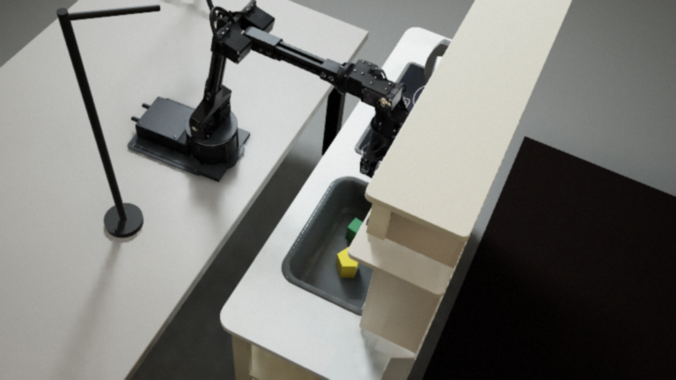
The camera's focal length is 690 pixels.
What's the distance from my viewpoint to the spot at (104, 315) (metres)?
~1.17m

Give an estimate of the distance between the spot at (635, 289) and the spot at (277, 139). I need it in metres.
~1.04m

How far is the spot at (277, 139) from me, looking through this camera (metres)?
~1.43m

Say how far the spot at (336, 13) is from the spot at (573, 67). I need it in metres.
~0.81m

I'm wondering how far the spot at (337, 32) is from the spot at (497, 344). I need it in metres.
~0.84m

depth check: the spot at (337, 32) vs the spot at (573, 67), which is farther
The spot at (573, 67)

